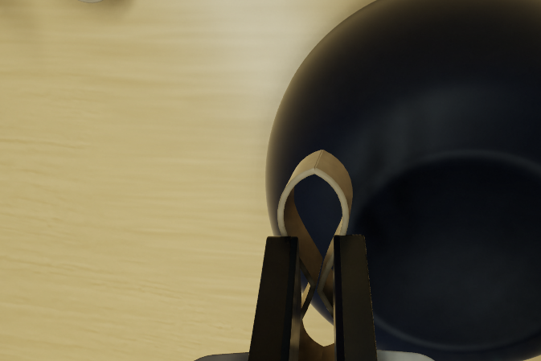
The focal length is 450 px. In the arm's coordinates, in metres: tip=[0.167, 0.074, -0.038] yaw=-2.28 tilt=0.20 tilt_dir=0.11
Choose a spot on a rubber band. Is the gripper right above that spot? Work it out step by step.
Rubber band: pixel (327, 164)
Spot straight below the gripper: (341, 171)
Gap right in the picture ≈ 0.003 m
Gap up in the picture ≈ 0.025 m
Picture right, in the arm's axes = (cos(yaw), sin(yaw)) = (cos(-2.28), sin(-2.28)) = (-0.651, -0.759)
Picture up, in the arm's axes = (-sin(yaw), cos(yaw)) = (0.759, -0.651)
Move = gap right × picture right + gap up × picture up = 0.003 × (-0.651, -0.759) + 0.025 × (0.759, -0.651) = (0.017, -0.019) m
New position = tip + move = (0.167, 0.074) + (0.017, -0.019) = (0.184, 0.055) m
Length of the move = √(0.017² + (-0.019)²) = 0.025 m
Lined up (within 0.02 m)? 0.025 ≥ 0.02, so no
